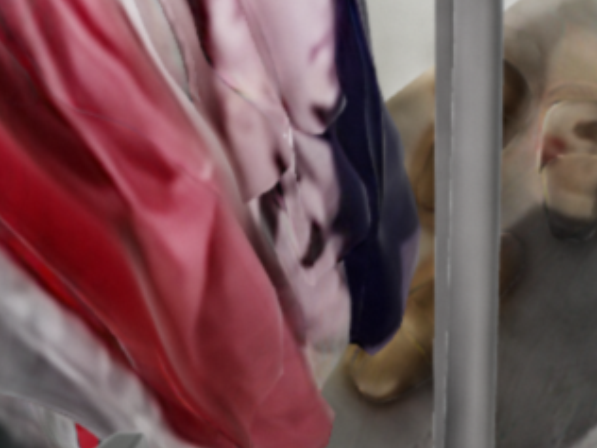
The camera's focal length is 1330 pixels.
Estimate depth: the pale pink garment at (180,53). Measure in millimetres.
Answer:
I'd say 513mm.
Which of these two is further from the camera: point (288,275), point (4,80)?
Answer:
I think point (288,275).
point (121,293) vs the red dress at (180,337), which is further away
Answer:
The red dress at (180,337) is more distant.
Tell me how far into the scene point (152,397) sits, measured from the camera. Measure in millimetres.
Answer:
I'd say 597mm.
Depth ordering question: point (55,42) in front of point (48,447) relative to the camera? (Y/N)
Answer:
Y
